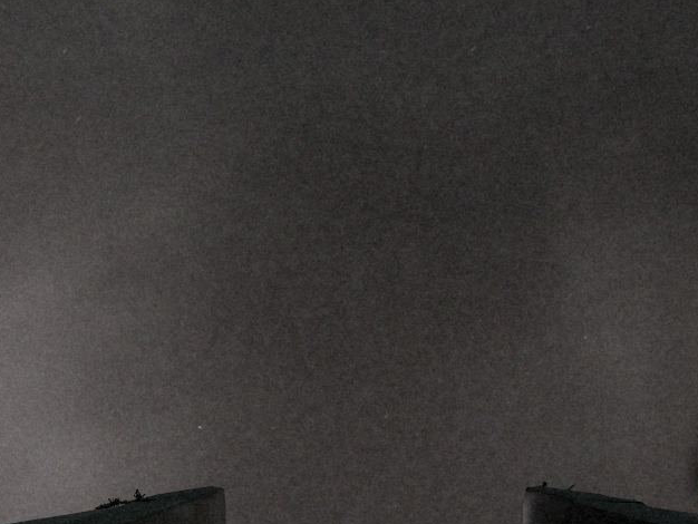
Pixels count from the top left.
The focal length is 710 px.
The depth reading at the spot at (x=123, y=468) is 265 millimetres.
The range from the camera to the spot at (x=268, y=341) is 256 millimetres.
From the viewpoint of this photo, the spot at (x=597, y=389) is 261 millimetres away.
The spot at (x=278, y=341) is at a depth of 256 millimetres.
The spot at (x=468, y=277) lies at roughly 254 millimetres from the camera.
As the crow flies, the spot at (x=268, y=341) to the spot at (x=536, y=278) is 99 millimetres.
